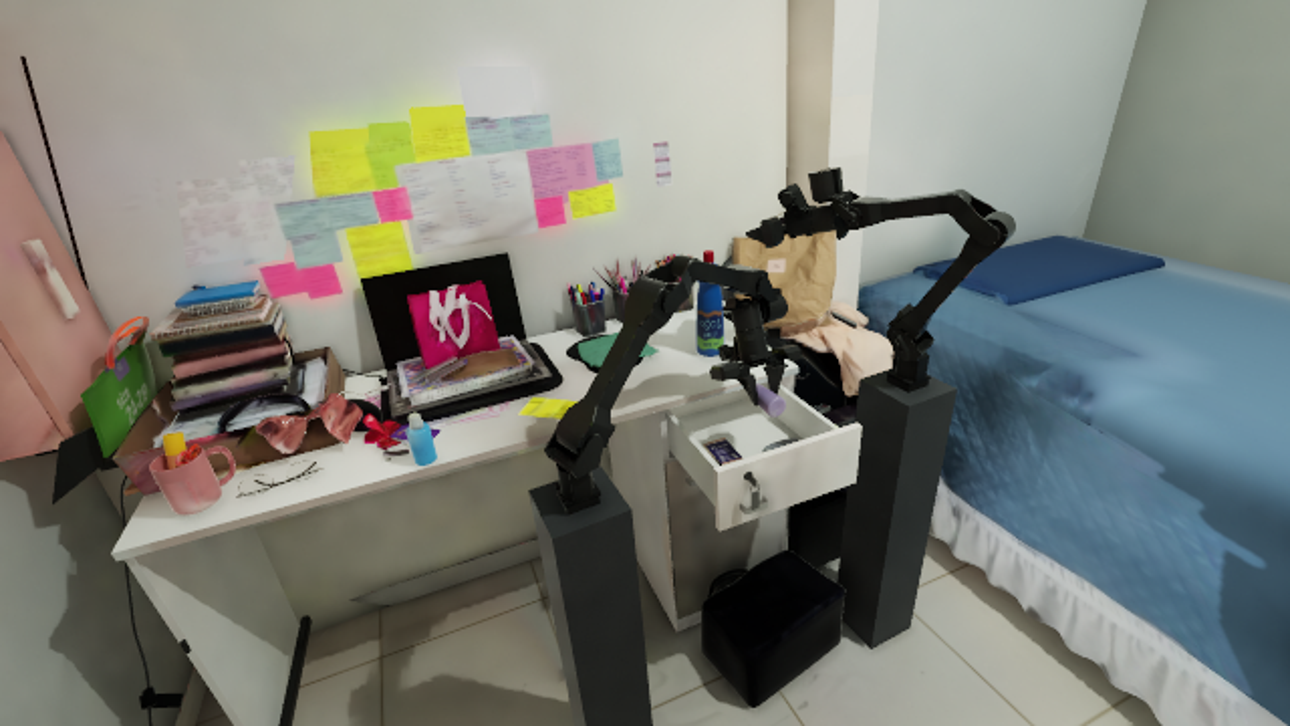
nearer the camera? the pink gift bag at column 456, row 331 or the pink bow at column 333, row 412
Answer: The pink bow
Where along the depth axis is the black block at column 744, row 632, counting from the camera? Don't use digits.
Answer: One hundred forty-one centimetres
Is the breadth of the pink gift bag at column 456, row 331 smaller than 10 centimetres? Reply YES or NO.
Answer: NO
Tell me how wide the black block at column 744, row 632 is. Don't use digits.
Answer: Thirty-seven centimetres
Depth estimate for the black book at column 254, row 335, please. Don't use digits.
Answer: One hundred twenty-seven centimetres
